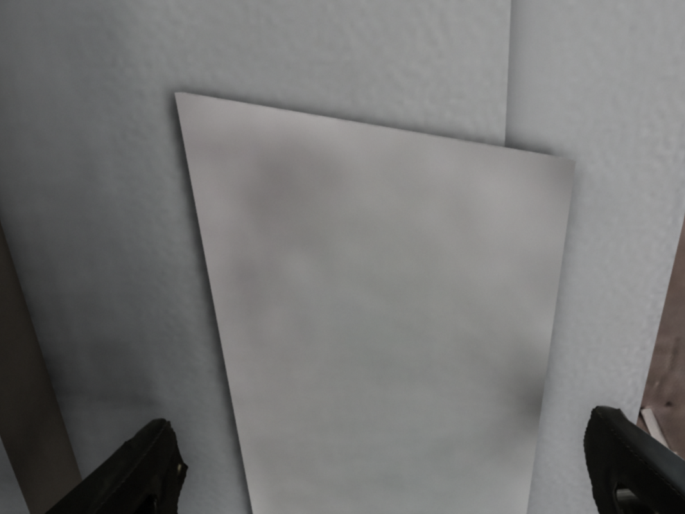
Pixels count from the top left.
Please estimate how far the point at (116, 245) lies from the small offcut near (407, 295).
63 millimetres
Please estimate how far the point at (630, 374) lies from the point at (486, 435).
39 millimetres
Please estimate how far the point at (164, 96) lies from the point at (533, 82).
71 millimetres
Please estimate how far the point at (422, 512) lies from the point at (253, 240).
84 millimetres
